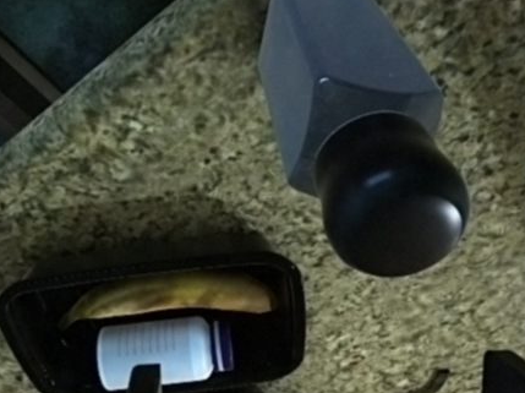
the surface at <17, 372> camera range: 20.1 inches
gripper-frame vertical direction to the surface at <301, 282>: down
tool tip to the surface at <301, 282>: 9.0 inches
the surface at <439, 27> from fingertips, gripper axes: right: 4.1 inches, then up: 4.9 inches, then forward: 7.1 inches
